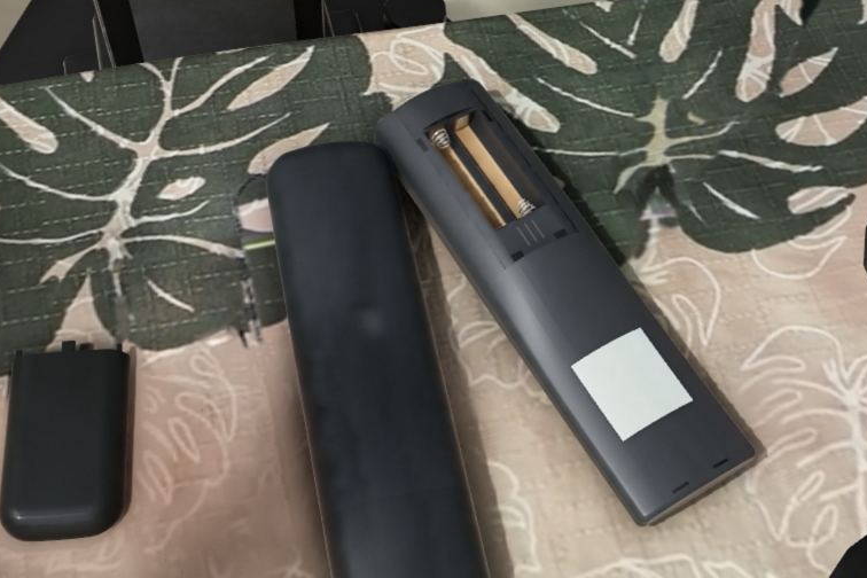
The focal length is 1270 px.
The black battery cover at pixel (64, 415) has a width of 3.8 centimetres.
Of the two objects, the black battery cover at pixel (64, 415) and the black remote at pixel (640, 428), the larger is the black remote.
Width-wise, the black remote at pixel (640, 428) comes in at 4.7 centimetres.
